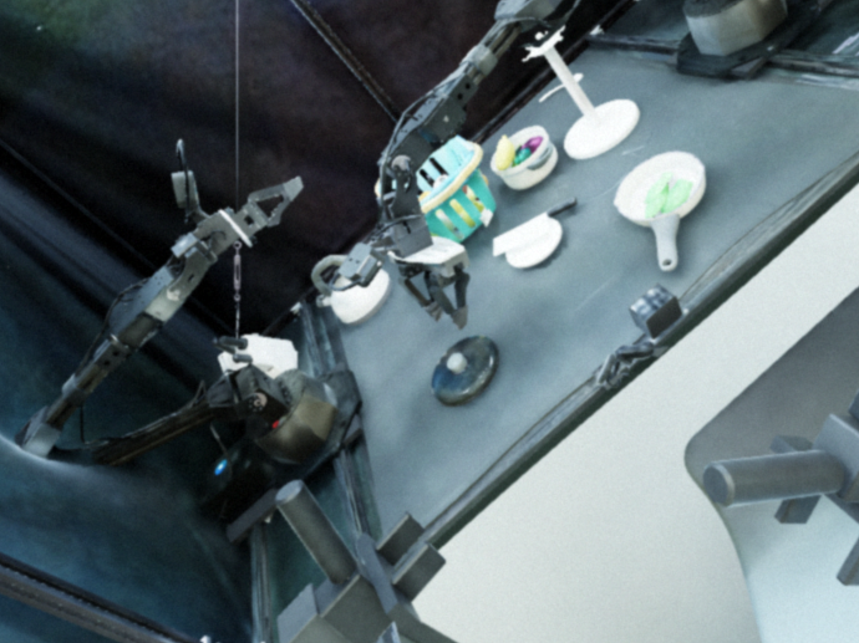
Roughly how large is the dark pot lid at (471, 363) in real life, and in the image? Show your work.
True span ≈ 11.2 cm
Opposite edges: (436, 399), (493, 342)
Span in the image = √((493 − 436)² + (399 − 342)²) = 81 px
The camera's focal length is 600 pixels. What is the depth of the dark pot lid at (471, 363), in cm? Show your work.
Depth = focal length × true span / span in the image = 600 × 11.2 / 81 = 83.0 cm
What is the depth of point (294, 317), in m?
1.350
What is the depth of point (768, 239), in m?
0.675
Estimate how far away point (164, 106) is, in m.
1.143
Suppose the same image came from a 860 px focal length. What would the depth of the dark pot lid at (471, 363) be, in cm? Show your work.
Depth = focal length × true span / span in the image = 860 × 11.2 / 81 = 118.9 cm
